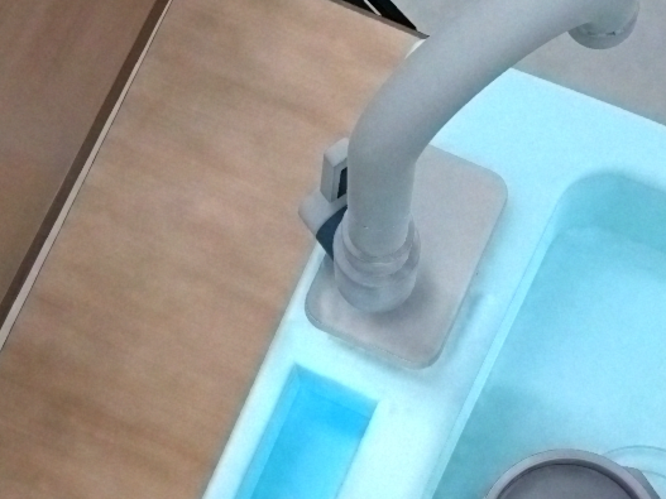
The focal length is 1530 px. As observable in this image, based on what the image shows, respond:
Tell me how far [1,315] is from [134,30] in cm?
11.4

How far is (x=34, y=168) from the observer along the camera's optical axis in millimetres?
546

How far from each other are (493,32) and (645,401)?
26.0 centimetres

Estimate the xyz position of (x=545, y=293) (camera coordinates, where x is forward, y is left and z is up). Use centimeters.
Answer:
(60.4, -8.4, -1.8)

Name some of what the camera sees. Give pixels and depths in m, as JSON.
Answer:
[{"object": "gray faucet", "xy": [353, 233], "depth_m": 0.467}]

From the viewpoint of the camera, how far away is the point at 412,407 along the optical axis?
53.4cm

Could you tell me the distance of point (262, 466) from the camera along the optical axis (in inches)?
22.03

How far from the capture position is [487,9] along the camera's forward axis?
375 millimetres

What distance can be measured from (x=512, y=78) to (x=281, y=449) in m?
0.162

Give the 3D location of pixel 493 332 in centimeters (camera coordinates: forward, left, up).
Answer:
(54.1, -5.7, -3.0)

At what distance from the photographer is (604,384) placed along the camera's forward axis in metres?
0.595

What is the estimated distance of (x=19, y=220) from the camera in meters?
0.541

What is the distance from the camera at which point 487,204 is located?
1.786 ft

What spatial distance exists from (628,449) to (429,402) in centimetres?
10.0

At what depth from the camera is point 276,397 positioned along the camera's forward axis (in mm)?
536
